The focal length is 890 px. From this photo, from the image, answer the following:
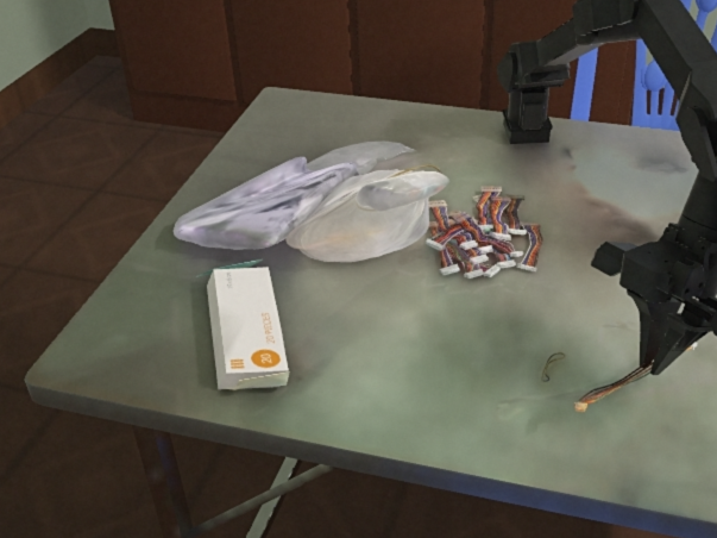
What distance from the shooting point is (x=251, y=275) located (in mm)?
1030

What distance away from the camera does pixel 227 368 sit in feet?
2.981

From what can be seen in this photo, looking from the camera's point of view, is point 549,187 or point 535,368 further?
point 549,187

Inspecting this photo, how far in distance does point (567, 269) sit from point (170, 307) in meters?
0.473

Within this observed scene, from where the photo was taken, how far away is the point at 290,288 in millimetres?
1054

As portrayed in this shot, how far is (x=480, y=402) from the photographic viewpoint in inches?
35.20

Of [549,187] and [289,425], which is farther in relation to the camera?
[549,187]

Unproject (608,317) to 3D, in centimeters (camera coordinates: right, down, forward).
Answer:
(28.2, 5.4, 99.0)

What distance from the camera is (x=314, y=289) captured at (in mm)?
1051

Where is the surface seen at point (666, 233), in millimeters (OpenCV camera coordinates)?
(287, -33, 816)

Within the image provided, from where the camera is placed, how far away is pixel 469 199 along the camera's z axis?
46.96 inches

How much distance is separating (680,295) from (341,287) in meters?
0.419

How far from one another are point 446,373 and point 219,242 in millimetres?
334

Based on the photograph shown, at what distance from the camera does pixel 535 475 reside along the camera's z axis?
0.818 m

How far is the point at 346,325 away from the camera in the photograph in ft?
3.271

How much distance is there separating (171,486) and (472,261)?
0.457 meters

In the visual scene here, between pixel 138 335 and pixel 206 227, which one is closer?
pixel 138 335
